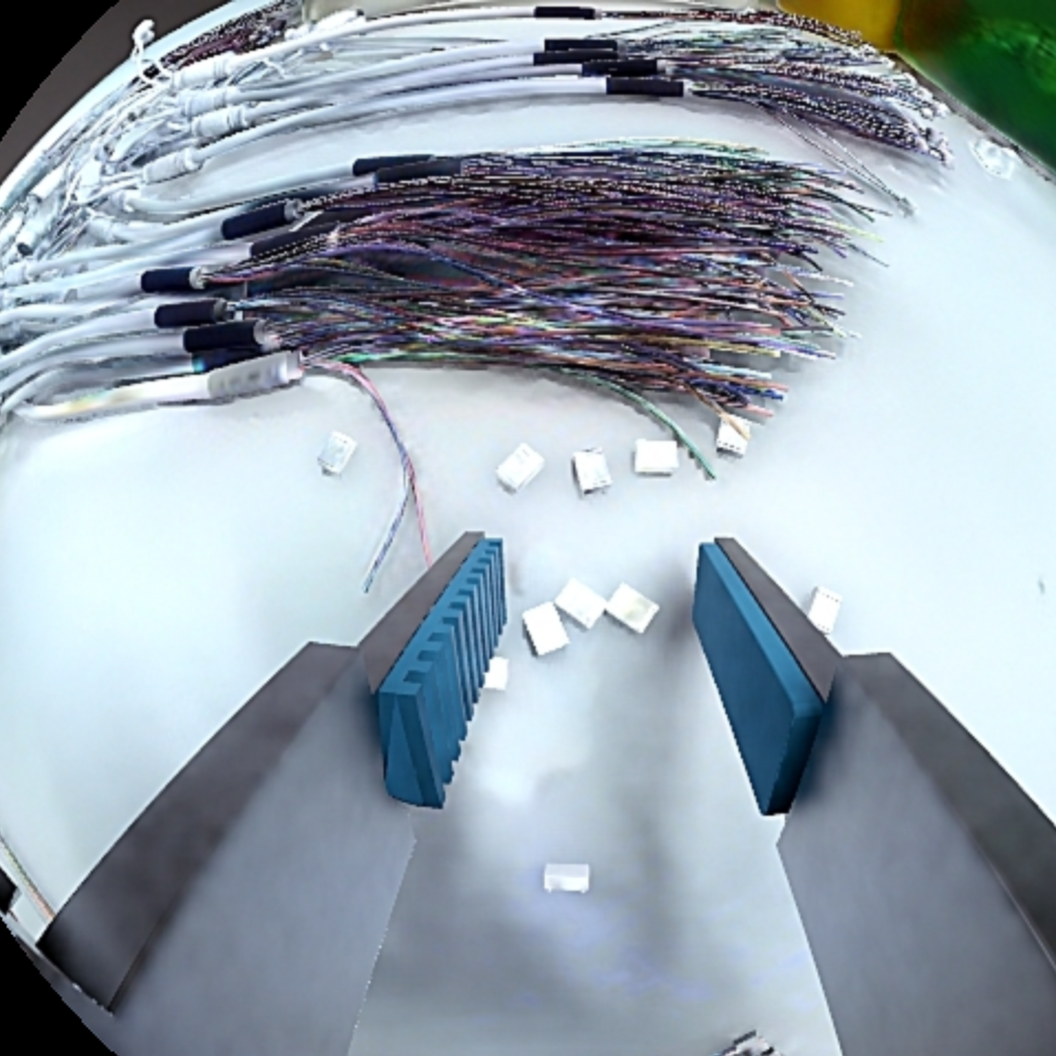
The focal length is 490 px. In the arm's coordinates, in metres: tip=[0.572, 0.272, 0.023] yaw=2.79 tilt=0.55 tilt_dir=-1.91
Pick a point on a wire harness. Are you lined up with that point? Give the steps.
Wire harness: pixel (450, 186)
Where the gripper would land: (598, 589)
Offset right in the picture ≈ -0.044 m
Offset up in the picture ≈ 0.104 m
Picture right, in the arm's axes = (cos(yaw), sin(yaw)) = (cos(2.79), sin(2.79)) = (-0.939, 0.344)
Picture up, in the arm's axes = (-sin(yaw), cos(yaw)) = (-0.344, -0.939)
Move = offset right × picture right + offset up × picture up = -0.044 × (-0.939, 0.344) + 0.104 × (-0.344, -0.939) = (0.006, -0.113) m
Goal = tip + move = (0.572, 0.272) + (0.006, -0.113) = (0.578, 0.159) m
Length of the move = √(0.006² + (-0.113)²) = 0.113 m
Lined up (within 0.02 m)? 0.113 ≥ 0.02, so no
